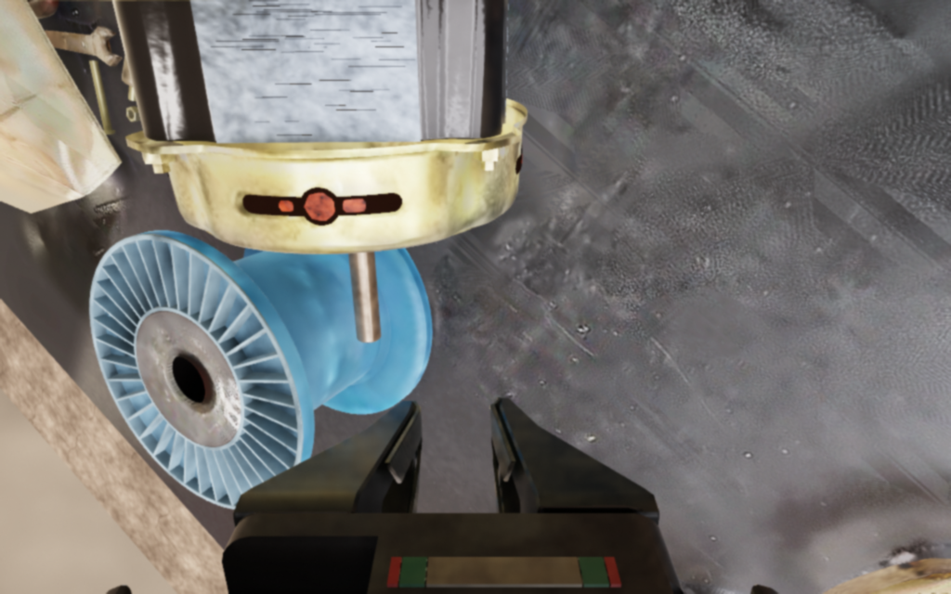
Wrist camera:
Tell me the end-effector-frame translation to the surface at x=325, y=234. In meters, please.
0.036 metres to the left, then 0.057 metres up, then 0.007 metres forward

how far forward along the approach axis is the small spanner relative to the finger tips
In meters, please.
0.219 metres

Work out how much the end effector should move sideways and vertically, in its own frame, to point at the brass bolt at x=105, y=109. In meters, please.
0.215 metres to the left, then 0.068 metres up

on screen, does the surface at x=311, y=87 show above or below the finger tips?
above

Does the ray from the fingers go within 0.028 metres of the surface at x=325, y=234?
nope

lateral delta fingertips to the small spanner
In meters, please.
0.206 metres to the left

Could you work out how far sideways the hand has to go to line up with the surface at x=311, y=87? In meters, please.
0.037 metres to the left

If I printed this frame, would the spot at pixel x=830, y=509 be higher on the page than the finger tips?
nope

